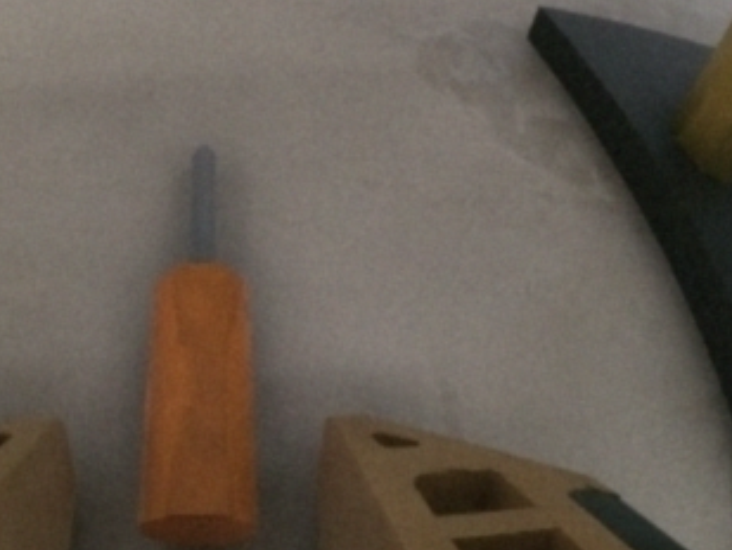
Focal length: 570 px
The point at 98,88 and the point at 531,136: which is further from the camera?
That's the point at 531,136.
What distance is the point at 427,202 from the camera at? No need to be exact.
The camera is 13 cm from the point at 427,202.
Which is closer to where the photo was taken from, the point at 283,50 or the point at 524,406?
It looks like the point at 524,406 is nearer.
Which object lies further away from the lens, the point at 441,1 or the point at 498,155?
The point at 441,1 is the farther one.
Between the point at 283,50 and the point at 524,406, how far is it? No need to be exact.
About 11 cm, straight-line.
